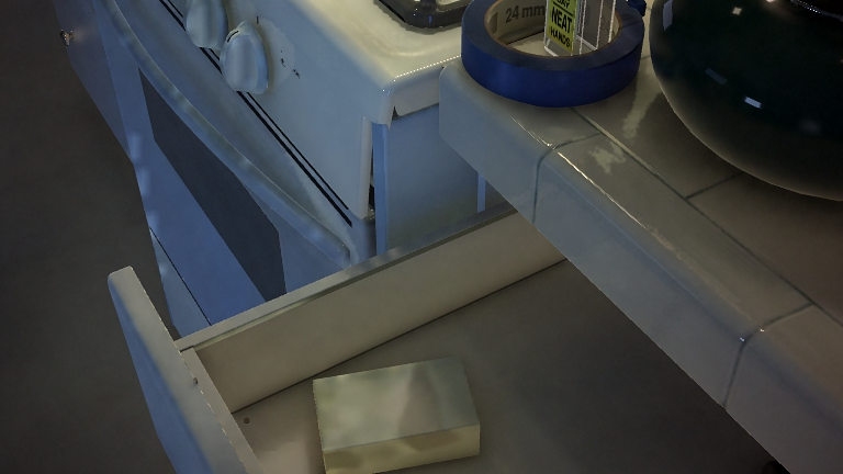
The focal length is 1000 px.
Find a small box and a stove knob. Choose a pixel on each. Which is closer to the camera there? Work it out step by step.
Small box: pixel (383, 425), depth ≈ 60.4 cm
Stove knob: pixel (249, 53), depth ≈ 74.4 cm
Depths: 60.4 < 74.4
Closer to the camera: small box
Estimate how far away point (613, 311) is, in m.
0.713
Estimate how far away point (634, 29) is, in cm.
59.9
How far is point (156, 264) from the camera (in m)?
1.856
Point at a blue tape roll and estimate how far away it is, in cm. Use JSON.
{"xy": [512, 79], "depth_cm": 57.9}
